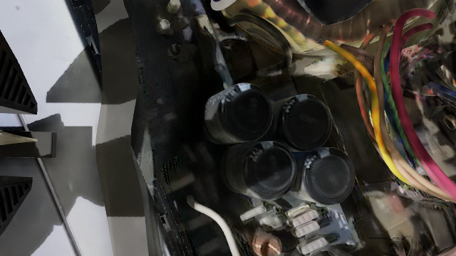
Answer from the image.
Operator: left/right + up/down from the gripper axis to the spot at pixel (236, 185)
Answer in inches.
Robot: right: 3.5, down: 0.8
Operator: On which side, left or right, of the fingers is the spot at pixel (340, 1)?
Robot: right
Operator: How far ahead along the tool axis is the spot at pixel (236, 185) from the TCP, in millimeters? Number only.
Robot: 90
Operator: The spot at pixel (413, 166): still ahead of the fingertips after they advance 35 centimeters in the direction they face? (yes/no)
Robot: no
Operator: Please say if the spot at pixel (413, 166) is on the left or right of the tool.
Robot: right
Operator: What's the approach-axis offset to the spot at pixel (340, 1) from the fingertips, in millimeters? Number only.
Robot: 67
